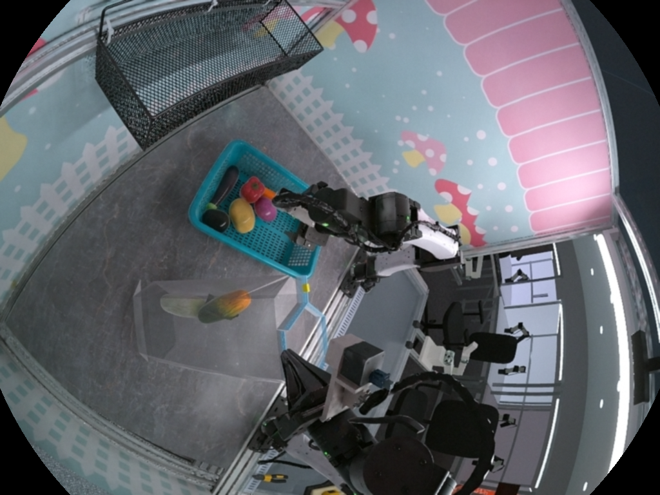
depth of the surface at (218, 269)
Use inches.
Roughly 23.1 inches.
Between the red bell pepper located at (252, 192) and the surface at (318, 122), how far is it? Use inches.
Straight line: 17.9 inches.
Let me know the depth of the black wire mesh basket located at (245, 82). Use inches.
11.6 inches.
What is the distance between the camera and the yellow potato located at (238, 216)? Use inches.
Depth: 23.2 inches.
